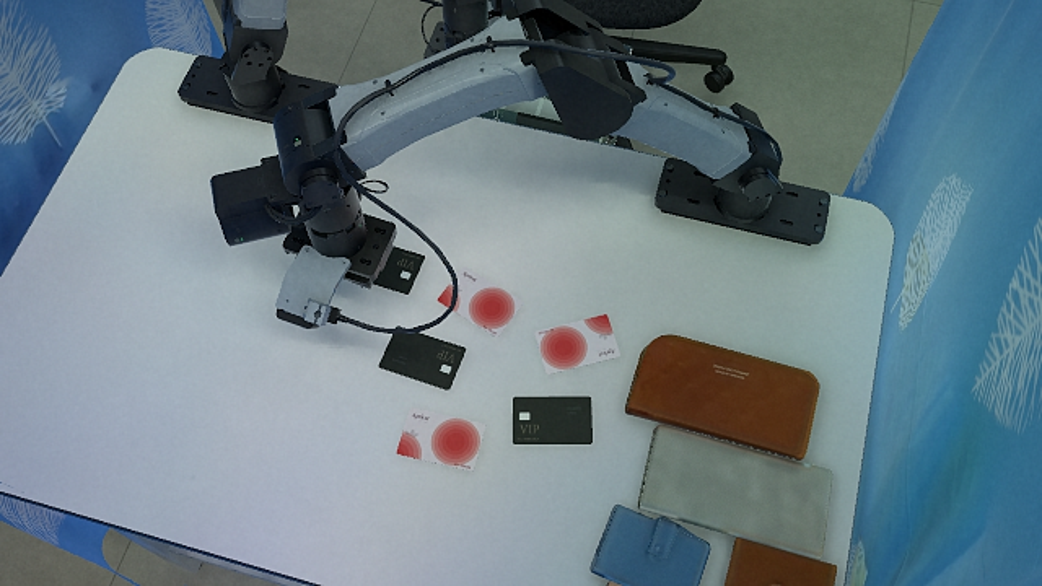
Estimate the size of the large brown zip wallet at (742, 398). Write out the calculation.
True size ≈ 19.5 cm
Opposite edges: (635, 370), (813, 417)
Size in pixels = √((813 − 635)² + (417 − 370)²) = 184 px
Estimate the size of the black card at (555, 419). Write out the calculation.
True size ≈ 8.6 cm
Opposite edges: (513, 419), (592, 419)
Size in pixels = 592 − 513 = 79 px
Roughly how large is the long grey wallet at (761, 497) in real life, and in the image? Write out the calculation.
True size ≈ 19.0 cm
Opposite edges: (644, 465), (826, 515)
Size in pixels = √((826 − 644)² + (515 − 465)²) = 189 px
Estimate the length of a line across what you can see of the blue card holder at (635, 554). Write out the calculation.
True size ≈ 10.7 cm
Opposite edges: (601, 537), (703, 571)
Size in pixels = √((703 − 601)² + (571 − 537)²) = 108 px
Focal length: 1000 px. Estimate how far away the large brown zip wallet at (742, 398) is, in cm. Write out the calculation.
Distance = focal length × true size ÷ size in pixels = 1000 × 19.5 ÷ 184 = 106.0 cm
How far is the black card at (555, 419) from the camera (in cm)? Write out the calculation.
Distance = focal length × true size ÷ size in pixels = 1000 × 8.6 ÷ 79 = 108.9 cm
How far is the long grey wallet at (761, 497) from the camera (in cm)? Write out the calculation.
Distance = focal length × true size ÷ size in pixels = 1000 × 19.0 ÷ 189 = 100.5 cm
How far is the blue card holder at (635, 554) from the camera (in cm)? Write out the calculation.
Distance = focal length × true size ÷ size in pixels = 1000 × 10.7 ÷ 108 = 99.1 cm
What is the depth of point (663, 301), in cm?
114.6
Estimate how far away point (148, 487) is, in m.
1.06
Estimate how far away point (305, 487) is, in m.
1.06
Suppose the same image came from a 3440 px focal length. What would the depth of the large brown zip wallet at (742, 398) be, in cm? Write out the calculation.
Distance = focal length × true size ÷ size in pixels = 3440 × 19.5 ÷ 184 = 364.6 cm
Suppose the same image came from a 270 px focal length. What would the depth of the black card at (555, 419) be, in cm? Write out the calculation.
Distance = focal length × true size ÷ size in pixels = 270 × 8.6 ÷ 79 = 29.4 cm
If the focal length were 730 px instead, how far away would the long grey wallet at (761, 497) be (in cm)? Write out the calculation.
Distance = focal length × true size ÷ size in pixels = 730 × 19.0 ÷ 189 = 73.4 cm
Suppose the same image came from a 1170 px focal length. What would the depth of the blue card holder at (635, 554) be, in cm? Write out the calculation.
Distance = focal length × true size ÷ size in pixels = 1170 × 10.7 ÷ 108 = 115.9 cm
